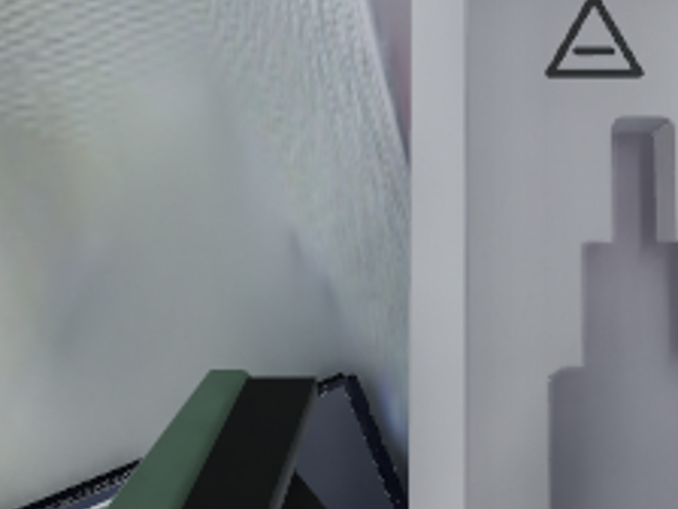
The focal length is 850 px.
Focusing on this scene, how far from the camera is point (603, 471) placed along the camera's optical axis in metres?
0.164

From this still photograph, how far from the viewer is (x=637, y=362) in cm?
16.2

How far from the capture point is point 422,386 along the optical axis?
5.25 inches

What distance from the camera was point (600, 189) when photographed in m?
0.145

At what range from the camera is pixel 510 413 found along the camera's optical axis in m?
0.148

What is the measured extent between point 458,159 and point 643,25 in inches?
1.77

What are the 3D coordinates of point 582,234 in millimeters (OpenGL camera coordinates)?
(43, 3, -145)

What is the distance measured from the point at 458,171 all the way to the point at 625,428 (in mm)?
68

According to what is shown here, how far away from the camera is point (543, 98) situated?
0.480 feet

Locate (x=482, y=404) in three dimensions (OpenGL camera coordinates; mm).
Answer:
(25, -26, -149)

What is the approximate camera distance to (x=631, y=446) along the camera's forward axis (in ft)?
0.534

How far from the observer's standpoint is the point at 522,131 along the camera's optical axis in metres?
0.147

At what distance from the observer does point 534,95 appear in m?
0.147

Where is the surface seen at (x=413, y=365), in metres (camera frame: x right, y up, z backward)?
(0.012, -0.017, -0.134)
